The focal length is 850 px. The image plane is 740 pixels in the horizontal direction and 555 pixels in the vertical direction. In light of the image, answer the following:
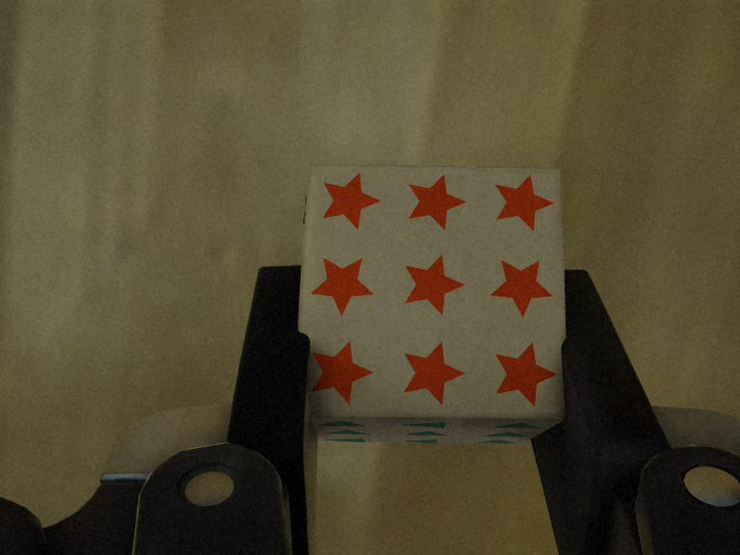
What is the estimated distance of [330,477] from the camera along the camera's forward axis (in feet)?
0.604

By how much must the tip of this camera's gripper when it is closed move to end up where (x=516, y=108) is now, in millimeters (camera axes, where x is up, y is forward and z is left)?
(41, 54, -22)

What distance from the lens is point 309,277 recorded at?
0.097 metres

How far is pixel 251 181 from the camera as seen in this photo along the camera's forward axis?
17.1cm

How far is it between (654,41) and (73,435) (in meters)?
0.143

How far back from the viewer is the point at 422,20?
166 mm

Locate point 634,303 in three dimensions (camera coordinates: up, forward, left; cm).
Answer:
(-0.6, 17.8, -5.5)

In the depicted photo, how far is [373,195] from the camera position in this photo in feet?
0.326

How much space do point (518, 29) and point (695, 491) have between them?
0.117 meters

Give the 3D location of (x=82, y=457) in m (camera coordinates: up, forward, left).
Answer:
(-0.038, 0.182, 0.061)

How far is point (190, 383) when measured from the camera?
0.179 meters

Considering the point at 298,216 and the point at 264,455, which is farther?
the point at 298,216

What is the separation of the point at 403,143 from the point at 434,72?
0.049 feet

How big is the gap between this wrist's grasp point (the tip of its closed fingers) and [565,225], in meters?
0.070

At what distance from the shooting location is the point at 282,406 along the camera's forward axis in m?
0.084

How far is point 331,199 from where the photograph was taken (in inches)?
3.91

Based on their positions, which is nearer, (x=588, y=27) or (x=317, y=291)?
(x=317, y=291)

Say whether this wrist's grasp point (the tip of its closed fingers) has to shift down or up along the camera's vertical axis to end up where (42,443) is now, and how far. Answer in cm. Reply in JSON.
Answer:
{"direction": "down", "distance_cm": 2.8}

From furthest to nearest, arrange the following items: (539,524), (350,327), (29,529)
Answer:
(539,524)
(350,327)
(29,529)

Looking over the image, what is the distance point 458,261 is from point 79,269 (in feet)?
0.339

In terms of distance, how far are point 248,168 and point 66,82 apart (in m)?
0.039

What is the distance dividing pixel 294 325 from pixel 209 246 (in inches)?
3.20

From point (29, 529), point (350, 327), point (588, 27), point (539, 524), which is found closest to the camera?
point (29, 529)

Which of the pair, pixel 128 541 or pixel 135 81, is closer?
pixel 128 541

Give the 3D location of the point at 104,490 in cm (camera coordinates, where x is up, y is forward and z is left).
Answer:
(-1.9, 7.7, 2.4)

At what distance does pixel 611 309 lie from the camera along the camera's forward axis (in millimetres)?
178

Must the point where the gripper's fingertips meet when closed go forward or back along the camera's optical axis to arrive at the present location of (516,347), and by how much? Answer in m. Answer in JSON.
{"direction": "back", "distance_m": 0.021}
